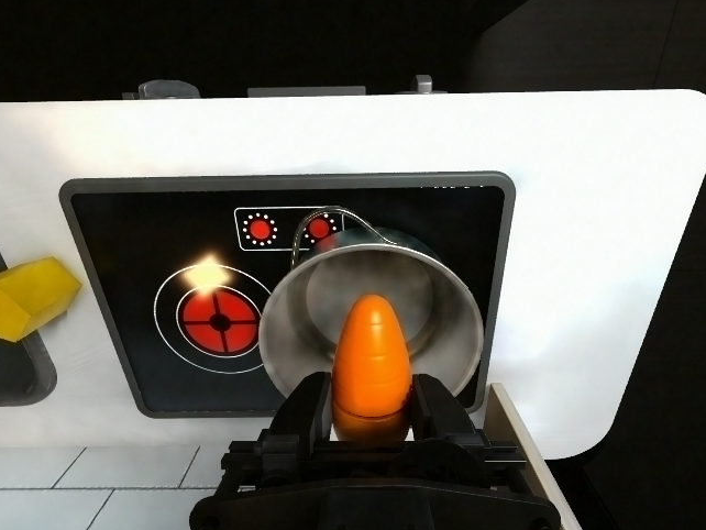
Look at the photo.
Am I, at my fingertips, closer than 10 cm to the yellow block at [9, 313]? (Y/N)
N
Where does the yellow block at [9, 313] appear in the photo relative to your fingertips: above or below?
above
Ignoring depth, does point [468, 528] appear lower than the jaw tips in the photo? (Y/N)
Y
